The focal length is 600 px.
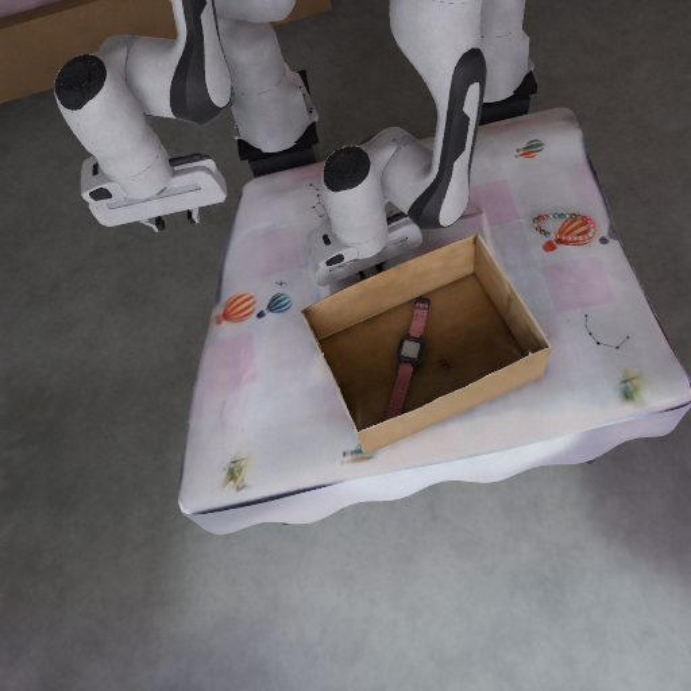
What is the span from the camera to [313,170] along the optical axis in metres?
1.243

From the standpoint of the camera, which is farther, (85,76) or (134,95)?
(134,95)

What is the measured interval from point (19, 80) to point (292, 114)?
5.009 feet

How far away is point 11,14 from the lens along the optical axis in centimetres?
202.9

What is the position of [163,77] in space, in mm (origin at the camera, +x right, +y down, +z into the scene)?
(-227, -335, 752)

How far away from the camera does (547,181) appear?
3.759 ft

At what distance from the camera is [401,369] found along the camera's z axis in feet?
3.360

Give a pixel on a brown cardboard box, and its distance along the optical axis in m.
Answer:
(498, 347), 1.021 m

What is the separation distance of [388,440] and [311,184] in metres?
0.567

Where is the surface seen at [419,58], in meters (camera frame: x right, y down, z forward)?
(0.091, -0.353, 0.741)

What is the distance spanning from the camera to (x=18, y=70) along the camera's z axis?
215.2 cm

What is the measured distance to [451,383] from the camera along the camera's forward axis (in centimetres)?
100.7

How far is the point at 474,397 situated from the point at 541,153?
53.9cm

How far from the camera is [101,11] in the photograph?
2.024 m

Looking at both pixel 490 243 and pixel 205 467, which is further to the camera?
pixel 490 243

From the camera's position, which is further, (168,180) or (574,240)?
(574,240)

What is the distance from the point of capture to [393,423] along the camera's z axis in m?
0.894

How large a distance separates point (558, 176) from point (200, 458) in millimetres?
839
